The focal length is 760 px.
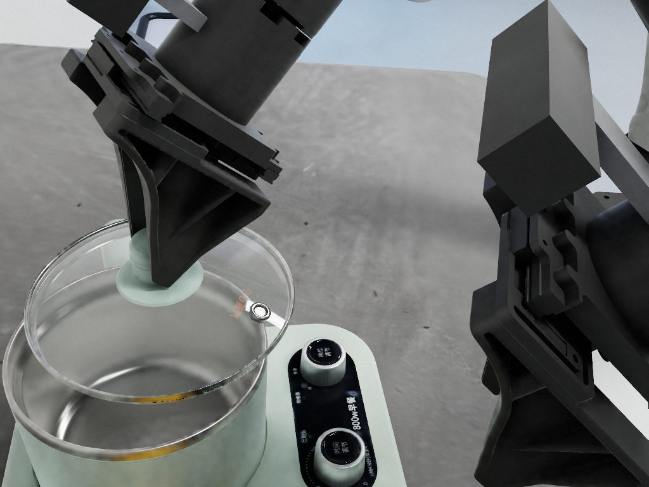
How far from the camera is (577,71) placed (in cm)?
25.9

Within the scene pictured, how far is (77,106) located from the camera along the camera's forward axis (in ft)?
3.187

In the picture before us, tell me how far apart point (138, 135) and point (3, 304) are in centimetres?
42.6

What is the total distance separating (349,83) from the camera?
1.054m

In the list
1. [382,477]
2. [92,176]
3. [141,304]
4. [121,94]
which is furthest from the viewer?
[92,176]

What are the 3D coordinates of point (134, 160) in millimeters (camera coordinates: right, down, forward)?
(-86, -38, 344)

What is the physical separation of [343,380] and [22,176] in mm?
483

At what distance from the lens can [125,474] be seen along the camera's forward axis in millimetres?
418

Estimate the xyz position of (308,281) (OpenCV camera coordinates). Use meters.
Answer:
(-0.016, 0.036, 0.733)

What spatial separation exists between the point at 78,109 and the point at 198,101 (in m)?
0.679

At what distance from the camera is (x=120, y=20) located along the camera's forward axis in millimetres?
295

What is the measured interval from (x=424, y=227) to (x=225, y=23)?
0.490 m

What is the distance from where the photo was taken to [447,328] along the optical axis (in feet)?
2.269

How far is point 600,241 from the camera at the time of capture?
277mm

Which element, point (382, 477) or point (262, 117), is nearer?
point (382, 477)

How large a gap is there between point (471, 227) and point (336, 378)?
12.33 inches

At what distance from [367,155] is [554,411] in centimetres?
64.0

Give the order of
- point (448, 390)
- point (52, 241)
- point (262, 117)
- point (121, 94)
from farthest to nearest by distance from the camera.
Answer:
1. point (262, 117)
2. point (52, 241)
3. point (448, 390)
4. point (121, 94)

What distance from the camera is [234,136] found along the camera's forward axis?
1.193 ft

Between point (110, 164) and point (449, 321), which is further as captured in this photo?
point (110, 164)

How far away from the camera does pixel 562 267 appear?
25.7 cm

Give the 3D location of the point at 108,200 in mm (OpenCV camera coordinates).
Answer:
(-233, -46, 819)
